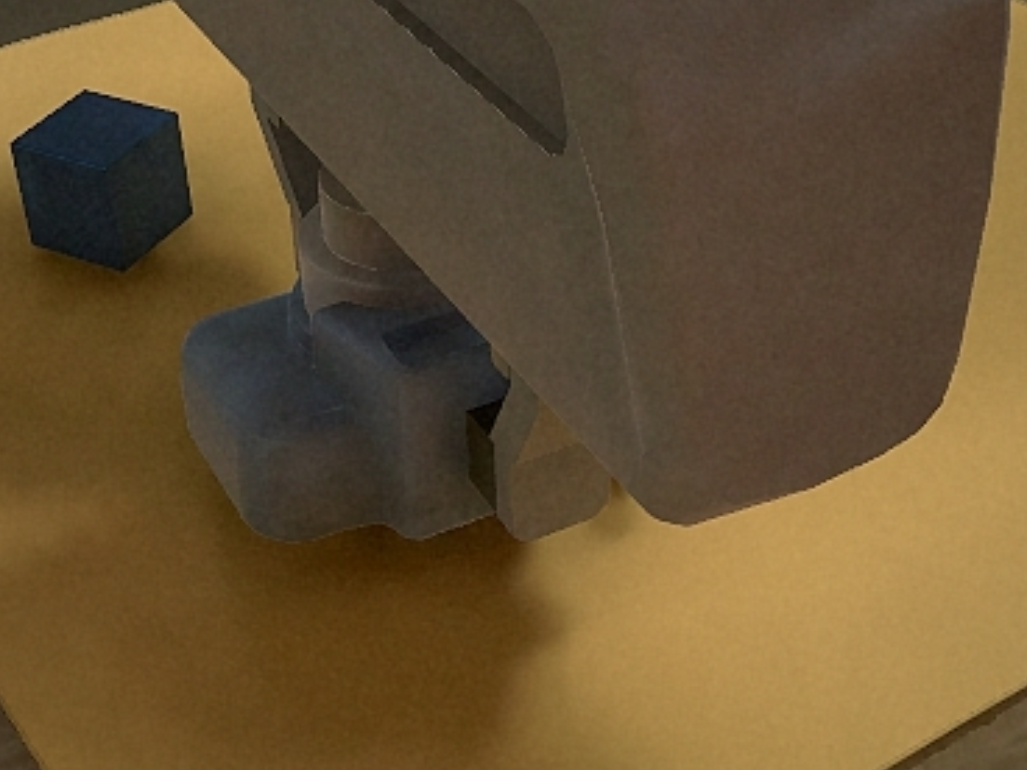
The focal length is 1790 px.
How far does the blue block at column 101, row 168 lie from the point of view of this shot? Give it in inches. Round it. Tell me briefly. Close to 14 inches.
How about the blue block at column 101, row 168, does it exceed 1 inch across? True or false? true
